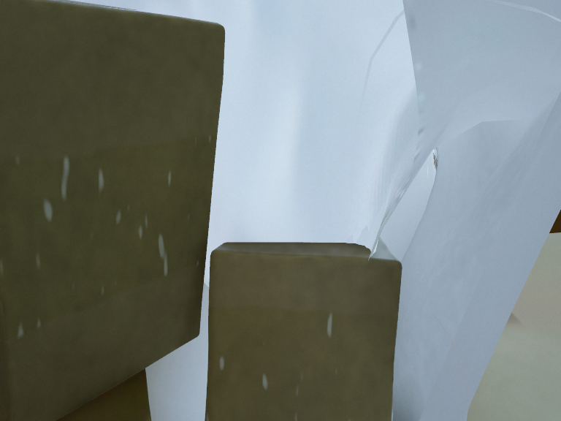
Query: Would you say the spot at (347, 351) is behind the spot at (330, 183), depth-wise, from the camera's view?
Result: Nope.
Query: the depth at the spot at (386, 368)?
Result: 17.5 centimetres.
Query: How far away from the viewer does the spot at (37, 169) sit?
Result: 11.7 centimetres.
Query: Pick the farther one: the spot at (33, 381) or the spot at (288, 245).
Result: The spot at (288, 245).
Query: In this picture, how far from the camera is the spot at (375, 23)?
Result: 23.7 centimetres.
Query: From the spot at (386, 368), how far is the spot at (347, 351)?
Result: 1.5 centimetres.
